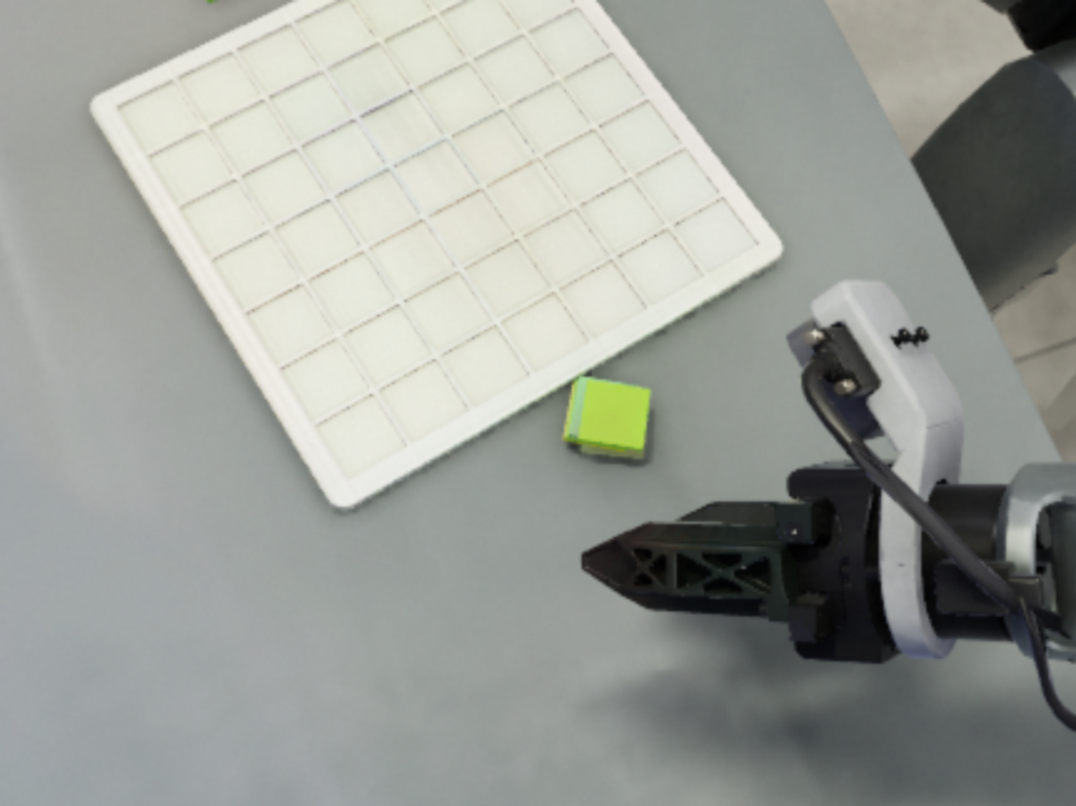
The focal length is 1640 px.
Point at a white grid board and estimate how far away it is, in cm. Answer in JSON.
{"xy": [460, 83], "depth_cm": 75.5}
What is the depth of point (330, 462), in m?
0.67
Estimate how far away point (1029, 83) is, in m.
0.85
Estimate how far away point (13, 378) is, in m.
0.68
